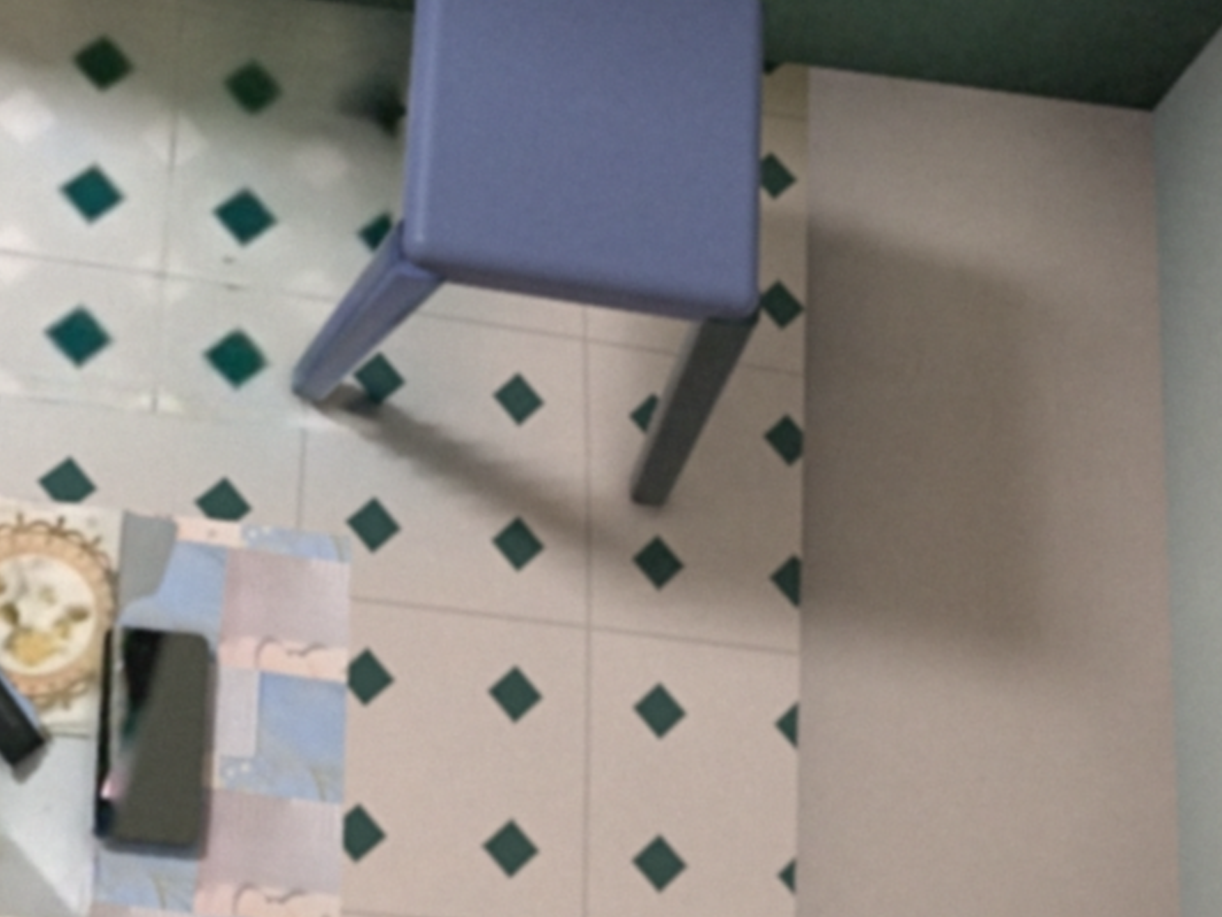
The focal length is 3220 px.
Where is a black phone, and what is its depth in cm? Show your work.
Location: (150, 720)
Edge pixels: (142, 843), (158, 630)
Apparent span = √((158 - 142)² + (843 - 630)²) = 214 px
Physical span ≈ 15.0 cm
Depth = focal length × physical span / apparent span = 3220 × 15.0 / 214 = 225.7 cm
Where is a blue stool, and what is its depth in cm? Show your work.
Location: (653, 95)
Edge pixels: (404, 156), (759, 267)
Apparent span = √((759 - 404)² + (267 - 156)²) = 372 px
Physical span ≈ 32.6 cm
Depth = focal length × physical span / apparent span = 3220 × 32.6 / 372 = 282.2 cm
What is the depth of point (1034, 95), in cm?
349.3
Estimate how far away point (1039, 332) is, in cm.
337.4
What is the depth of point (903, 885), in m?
3.079
